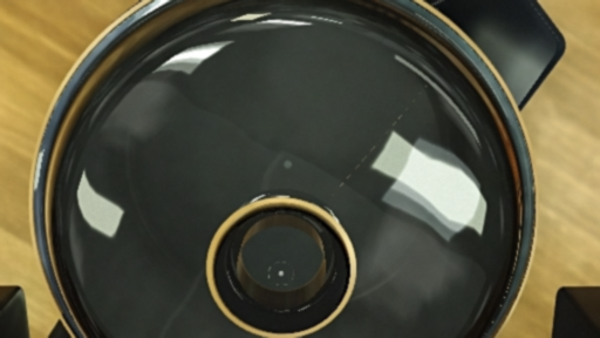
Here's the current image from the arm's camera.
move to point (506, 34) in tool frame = right: 5.1 centimeters; up: 4.3 centimeters; forward: 5.8 centimeters
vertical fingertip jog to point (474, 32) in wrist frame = up: 4.4 centimeters
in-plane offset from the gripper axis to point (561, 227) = right: 9.1 centimeters; down: 2.5 centimeters
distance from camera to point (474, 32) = 16.4 centimeters
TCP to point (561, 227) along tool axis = 11.3 centimeters
